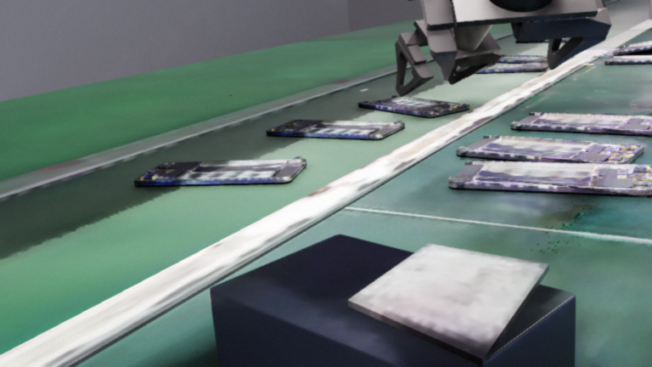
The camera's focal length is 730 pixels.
Work out how far the rectangular electronic assembly at (x=190, y=171) is from the spot at pixel (x=441, y=130). In cm, please.

29.9

dist the spot at pixel (x=541, y=133) to the spot at pixel (x=541, y=157)? In cm, please.

13.6

Estimate the distance that separates the spot at pixel (x=392, y=110) and the spot at pixel (x=473, y=332). In cm, please.

74.9

How far away from the viewer does the rectangular electronic assembly at (x=190, y=171) sit? In cm, please.

74.7

Give me the depth of the spot at pixel (x=519, y=32). In cm, please.

54.1

Guess how far the spot at pixel (x=473, y=332) is from the lens. In cm, please.

27.5

Depth reading at the spot at pixel (x=441, y=130)? In cm, please.

85.2

Say the depth of the spot at pixel (x=541, y=133). In cm, please.

80.3

